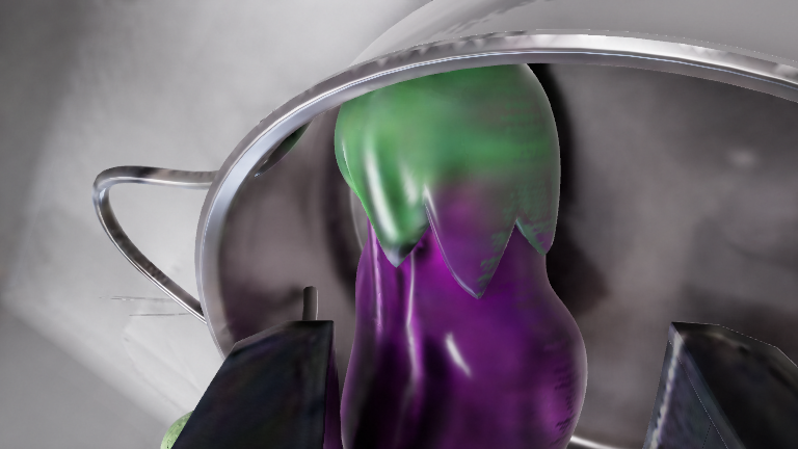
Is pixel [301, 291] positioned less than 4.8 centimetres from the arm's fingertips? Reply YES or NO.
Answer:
YES
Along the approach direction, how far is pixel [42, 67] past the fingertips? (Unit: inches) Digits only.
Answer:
1.2
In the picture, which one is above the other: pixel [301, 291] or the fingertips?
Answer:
pixel [301, 291]
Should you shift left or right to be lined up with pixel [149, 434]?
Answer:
left
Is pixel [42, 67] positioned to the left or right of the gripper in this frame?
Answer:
left
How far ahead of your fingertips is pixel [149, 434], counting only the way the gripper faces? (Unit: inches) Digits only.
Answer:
2.5
